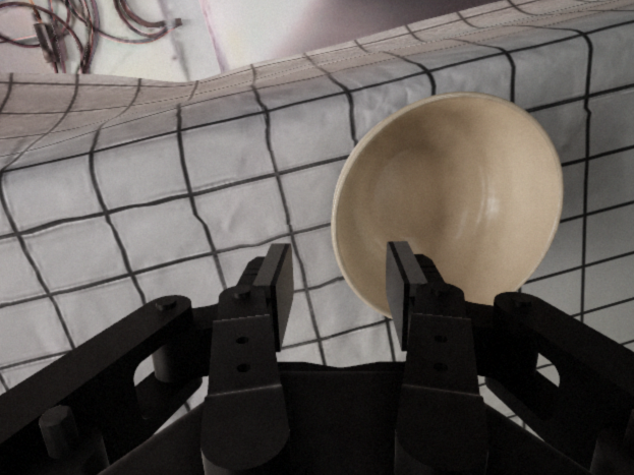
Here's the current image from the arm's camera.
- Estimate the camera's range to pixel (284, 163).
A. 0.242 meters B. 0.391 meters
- A. 0.242 meters
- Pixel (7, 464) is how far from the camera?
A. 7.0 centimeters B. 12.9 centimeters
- A. 7.0 centimeters
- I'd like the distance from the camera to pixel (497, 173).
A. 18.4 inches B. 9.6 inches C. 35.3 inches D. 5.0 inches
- B. 9.6 inches
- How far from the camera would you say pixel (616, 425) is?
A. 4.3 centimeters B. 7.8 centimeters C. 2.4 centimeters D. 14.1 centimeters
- B. 7.8 centimeters
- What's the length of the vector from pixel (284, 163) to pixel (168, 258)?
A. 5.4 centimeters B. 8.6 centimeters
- B. 8.6 centimeters
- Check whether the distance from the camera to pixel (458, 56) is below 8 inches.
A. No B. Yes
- A. No
